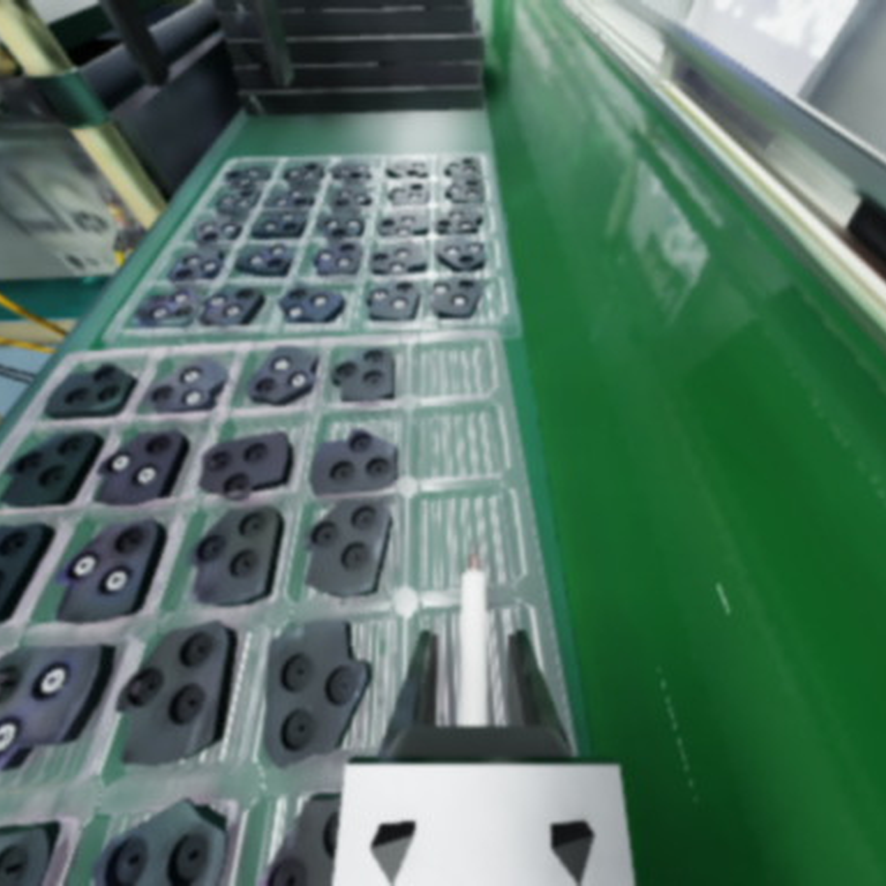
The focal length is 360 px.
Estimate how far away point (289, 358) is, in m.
0.243
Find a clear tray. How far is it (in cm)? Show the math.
Position in the image: (494, 280)
Edge pixels: (159, 254), (505, 244)
Size in the image = √((505 − 159)² + (254 − 244)²) = 346 px
Actual size ≈ 30.0 cm
Distance = focal length × actual size ÷ size in the image = 360 × 30.0 ÷ 346 = 31.2 cm
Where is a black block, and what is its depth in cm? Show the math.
Position in the image: (464, 261)
Edge pixels: (438, 253), (486, 253)
Size in the image = 486 − 438 = 48 px
Actual size ≈ 4.2 cm
Distance = focal length × actual size ÷ size in the image = 360 × 4.2 ÷ 48 = 31.5 cm
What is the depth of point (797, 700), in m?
0.154
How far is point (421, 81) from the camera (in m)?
0.500
